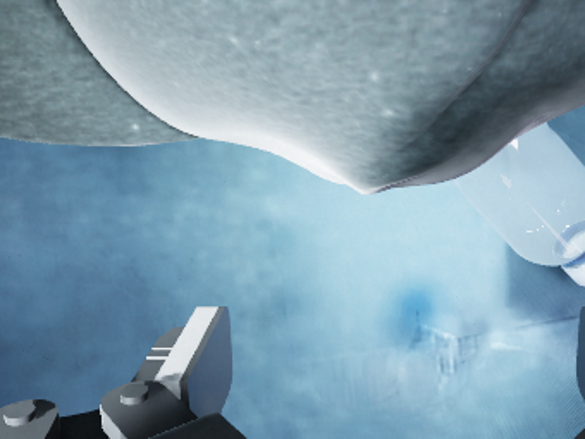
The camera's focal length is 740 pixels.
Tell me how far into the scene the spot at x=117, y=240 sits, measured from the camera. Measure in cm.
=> 41.1 cm, roughly.
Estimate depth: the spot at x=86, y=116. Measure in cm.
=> The spot at x=86, y=116 sits about 24.5 cm away.
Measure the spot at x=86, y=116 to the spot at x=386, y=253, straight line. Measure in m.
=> approx 0.221 m
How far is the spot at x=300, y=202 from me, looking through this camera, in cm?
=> Looks like 41.5 cm.
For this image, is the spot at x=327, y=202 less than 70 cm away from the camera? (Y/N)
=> Y.
